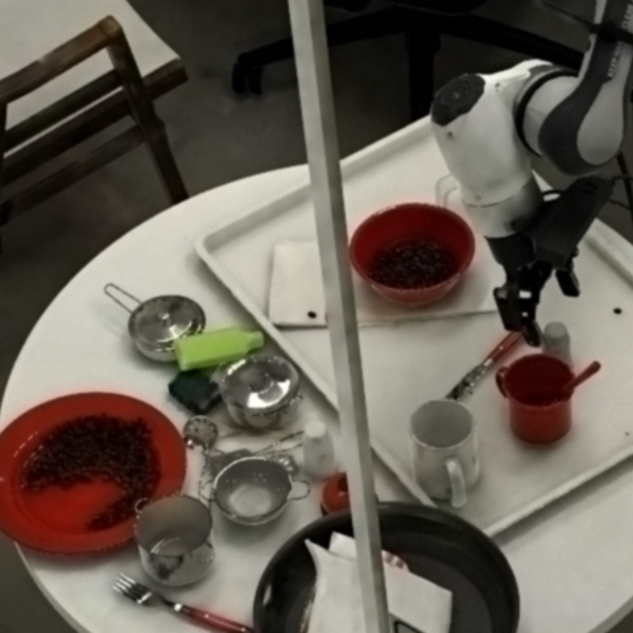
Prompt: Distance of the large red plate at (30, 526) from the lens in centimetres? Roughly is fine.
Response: 316 centimeters

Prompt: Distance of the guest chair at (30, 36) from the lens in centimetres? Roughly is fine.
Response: 433 centimeters

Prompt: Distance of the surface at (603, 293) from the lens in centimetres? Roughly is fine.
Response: 335 centimeters

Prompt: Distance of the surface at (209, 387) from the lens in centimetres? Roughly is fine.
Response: 329 centimeters

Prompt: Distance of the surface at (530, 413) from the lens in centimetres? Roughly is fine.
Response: 314 centimeters

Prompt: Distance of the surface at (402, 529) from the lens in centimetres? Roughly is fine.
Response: 310 centimeters

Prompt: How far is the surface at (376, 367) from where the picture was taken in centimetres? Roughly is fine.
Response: 330 centimeters

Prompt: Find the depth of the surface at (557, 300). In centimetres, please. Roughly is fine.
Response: 335 centimeters

